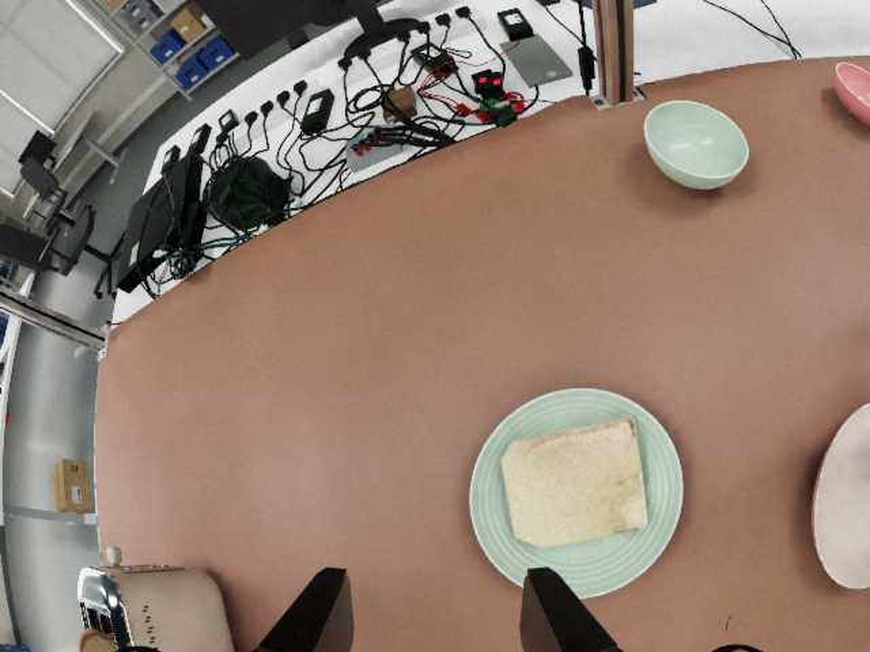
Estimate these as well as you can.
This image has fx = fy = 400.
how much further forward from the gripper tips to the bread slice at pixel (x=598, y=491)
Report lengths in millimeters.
Roughly 239 mm.
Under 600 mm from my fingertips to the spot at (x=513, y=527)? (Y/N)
Y.
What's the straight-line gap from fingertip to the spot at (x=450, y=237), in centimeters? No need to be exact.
Roughly 45 cm.
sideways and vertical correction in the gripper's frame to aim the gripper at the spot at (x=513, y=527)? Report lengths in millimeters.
Right: 72 mm, down: 92 mm.
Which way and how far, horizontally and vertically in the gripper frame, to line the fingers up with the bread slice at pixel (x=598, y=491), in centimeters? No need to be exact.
Right: 15 cm, down: 5 cm.
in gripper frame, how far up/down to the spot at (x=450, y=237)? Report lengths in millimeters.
Up: 223 mm.
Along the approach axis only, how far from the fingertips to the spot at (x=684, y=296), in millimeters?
Roughly 274 mm.
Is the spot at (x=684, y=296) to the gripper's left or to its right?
Right.
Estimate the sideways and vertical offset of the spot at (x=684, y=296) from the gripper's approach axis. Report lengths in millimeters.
Right: 267 mm, up: 130 mm.
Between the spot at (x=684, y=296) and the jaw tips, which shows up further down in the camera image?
The jaw tips.
